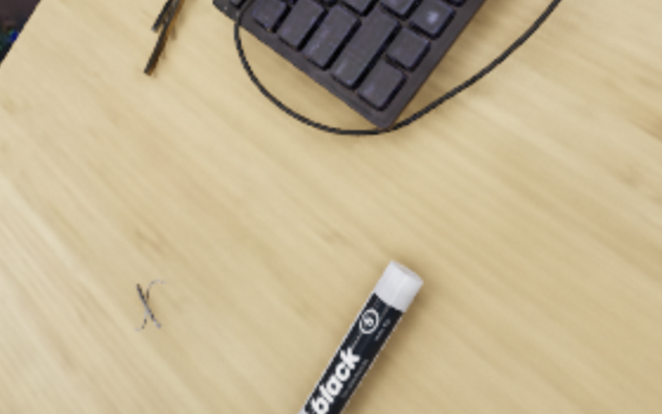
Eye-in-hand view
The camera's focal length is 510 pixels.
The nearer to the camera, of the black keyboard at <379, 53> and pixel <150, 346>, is the black keyboard at <379, 53>.
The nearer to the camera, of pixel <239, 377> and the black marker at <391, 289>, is the black marker at <391, 289>.
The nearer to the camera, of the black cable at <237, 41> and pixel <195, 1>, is the black cable at <237, 41>.
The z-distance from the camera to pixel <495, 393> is 23.3 centimeters.
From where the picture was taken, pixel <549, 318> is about 22.7 centimeters away.
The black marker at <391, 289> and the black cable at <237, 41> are 14.4 centimeters apart.
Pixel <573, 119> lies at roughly 22.9 centimeters from the camera.
